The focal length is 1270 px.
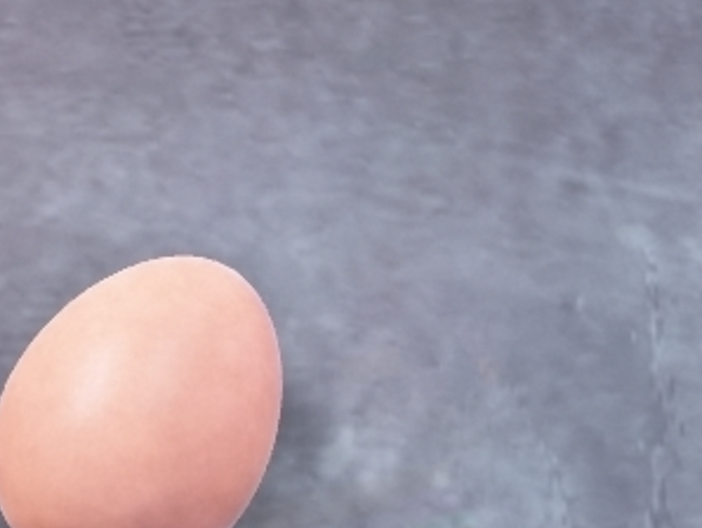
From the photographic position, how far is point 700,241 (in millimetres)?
269

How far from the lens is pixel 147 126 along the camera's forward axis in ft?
0.839

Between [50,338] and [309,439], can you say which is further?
[309,439]

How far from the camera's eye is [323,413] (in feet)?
0.771

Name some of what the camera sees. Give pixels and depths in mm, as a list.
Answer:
- brown egg (170,359): 189 mm

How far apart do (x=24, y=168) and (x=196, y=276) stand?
61 mm

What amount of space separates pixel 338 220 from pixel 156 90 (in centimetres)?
4.5

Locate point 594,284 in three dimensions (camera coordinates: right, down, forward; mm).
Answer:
(50, 4, 259)

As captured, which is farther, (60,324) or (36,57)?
(36,57)

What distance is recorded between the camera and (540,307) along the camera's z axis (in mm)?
254

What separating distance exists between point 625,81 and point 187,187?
10.2cm

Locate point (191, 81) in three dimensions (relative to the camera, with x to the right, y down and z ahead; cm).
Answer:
(-3.2, -3.7, 26.2)

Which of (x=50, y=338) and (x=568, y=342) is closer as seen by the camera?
(x=50, y=338)

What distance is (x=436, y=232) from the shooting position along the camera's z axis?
258 millimetres

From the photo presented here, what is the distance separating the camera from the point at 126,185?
9.80 inches

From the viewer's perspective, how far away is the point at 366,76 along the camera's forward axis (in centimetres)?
27.1

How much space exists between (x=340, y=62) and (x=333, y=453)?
86mm

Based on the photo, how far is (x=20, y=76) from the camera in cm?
25.5
